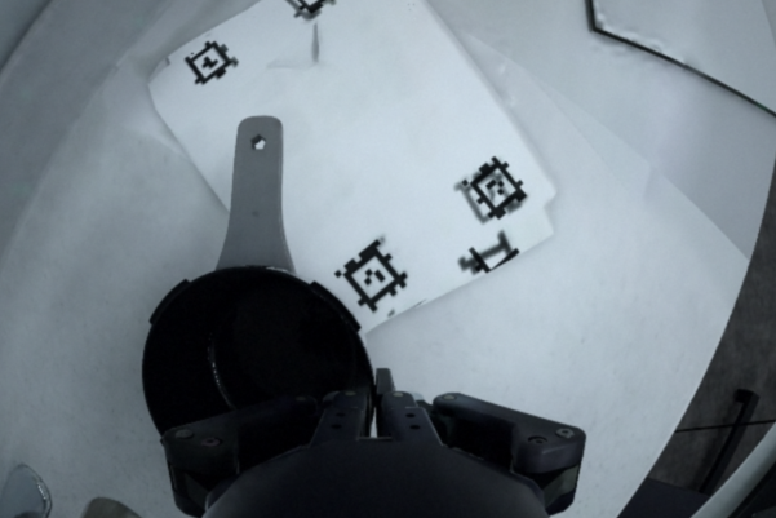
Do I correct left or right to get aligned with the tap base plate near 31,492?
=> left
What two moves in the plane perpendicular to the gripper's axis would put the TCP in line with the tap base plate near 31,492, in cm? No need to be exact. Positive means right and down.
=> (-34, 18)
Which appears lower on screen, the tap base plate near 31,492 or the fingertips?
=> the tap base plate near 31,492
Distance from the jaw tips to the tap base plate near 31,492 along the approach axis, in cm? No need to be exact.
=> 8
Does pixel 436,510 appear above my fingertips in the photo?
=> no
